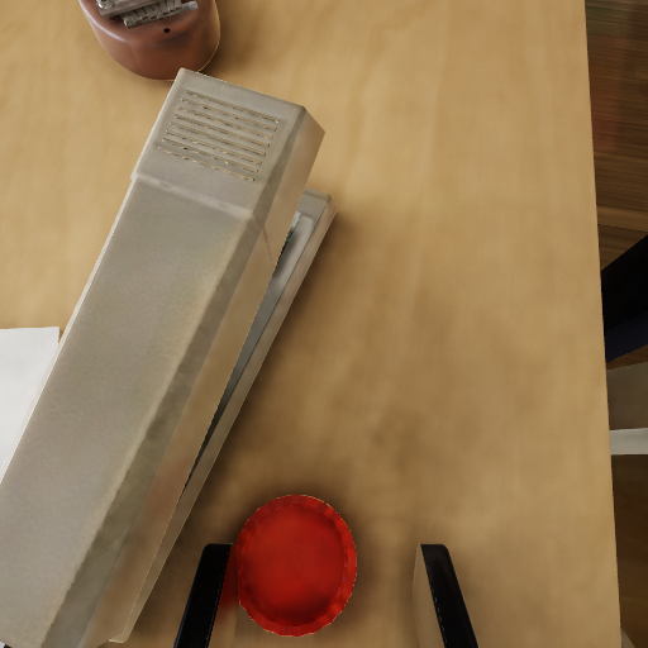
For the TCP to aim directly at the spot at pixel (560,352), the required in-plane correction is 0.07 meters right and 0.04 meters up.
In the photo, the spot at pixel (384,475) is found to the right of the gripper.
The vertical component of the spot at pixel (384,475)'s offset from the gripper axis, in the wrist image, is 0.01 meters up.
Getting the TCP in line with the spot at pixel (546,408) takes 0.07 meters right and 0.02 meters up.
